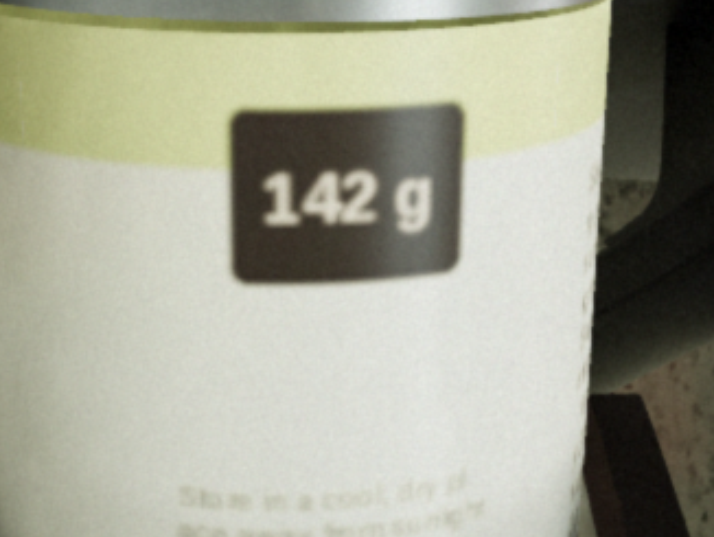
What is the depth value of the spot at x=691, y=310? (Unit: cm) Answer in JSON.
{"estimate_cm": 30.4}
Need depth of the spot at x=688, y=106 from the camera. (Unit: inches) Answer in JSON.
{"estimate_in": 11.5}
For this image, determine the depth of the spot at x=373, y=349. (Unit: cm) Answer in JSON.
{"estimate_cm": 10.7}
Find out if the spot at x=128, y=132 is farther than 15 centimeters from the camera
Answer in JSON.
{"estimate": false}
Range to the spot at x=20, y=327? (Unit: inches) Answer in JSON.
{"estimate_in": 4.4}
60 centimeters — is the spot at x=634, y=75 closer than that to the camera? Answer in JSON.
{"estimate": true}
